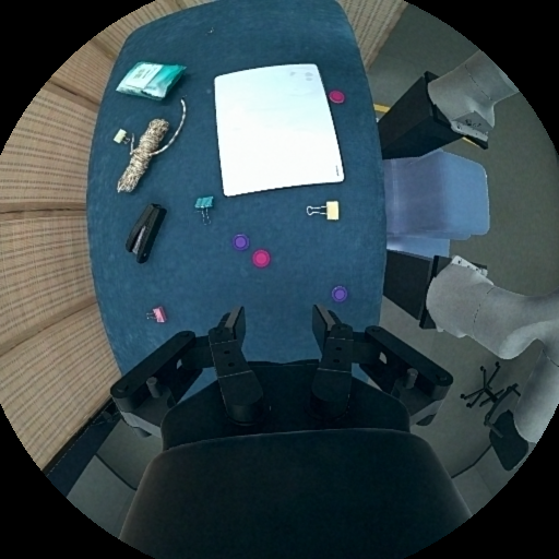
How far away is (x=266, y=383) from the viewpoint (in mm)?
70

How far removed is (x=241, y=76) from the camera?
0.957 ft

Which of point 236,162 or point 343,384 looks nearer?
point 343,384

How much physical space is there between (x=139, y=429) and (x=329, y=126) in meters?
0.465

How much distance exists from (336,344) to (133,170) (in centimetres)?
46.0

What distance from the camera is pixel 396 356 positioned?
0.263 feet

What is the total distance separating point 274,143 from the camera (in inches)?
13.06

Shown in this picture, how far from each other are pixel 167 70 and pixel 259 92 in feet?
0.735

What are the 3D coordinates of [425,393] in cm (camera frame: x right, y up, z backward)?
(5.8, -4.5, -6.1)

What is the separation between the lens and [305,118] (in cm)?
31.7

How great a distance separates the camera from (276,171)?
1.132 ft

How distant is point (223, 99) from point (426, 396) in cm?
50.9

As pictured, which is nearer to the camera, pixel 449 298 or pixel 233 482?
pixel 233 482

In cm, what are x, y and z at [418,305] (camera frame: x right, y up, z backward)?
(32.4, -6.0, -41.4)

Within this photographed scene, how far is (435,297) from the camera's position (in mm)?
362

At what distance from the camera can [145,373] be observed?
6.8 cm

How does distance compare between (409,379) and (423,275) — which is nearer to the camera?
(409,379)
